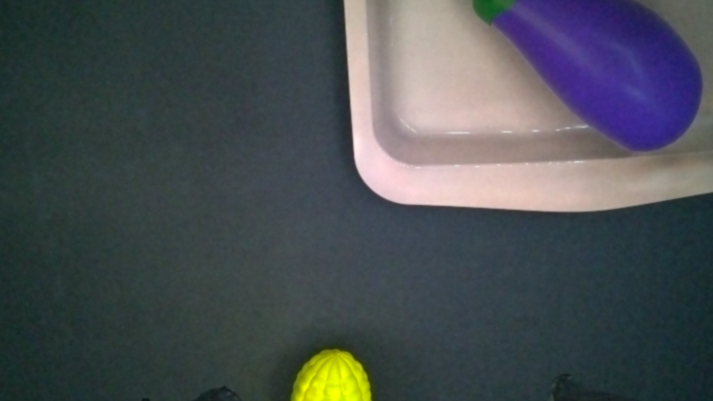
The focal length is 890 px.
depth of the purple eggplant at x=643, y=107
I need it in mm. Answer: 239 millimeters.
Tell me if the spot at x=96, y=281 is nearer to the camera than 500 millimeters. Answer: Yep.
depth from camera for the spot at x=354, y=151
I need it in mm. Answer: 267 millimeters.
